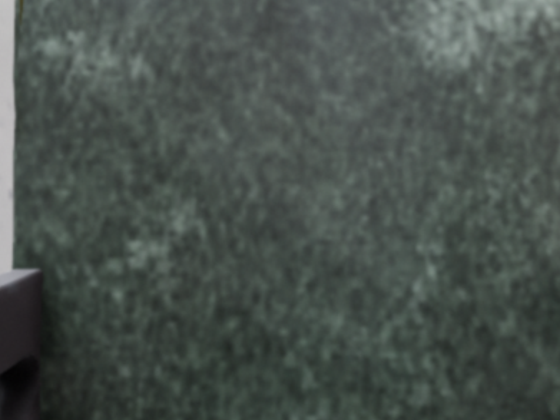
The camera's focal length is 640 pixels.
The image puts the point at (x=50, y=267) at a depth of 8.2cm.
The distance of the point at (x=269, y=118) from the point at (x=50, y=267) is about 3.4cm.
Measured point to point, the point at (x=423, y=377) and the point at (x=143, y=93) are 5.1cm apart.
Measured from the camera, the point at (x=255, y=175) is 8.3cm away.
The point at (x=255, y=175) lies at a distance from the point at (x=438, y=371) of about 3.4cm.
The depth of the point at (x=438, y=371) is 8.2cm.
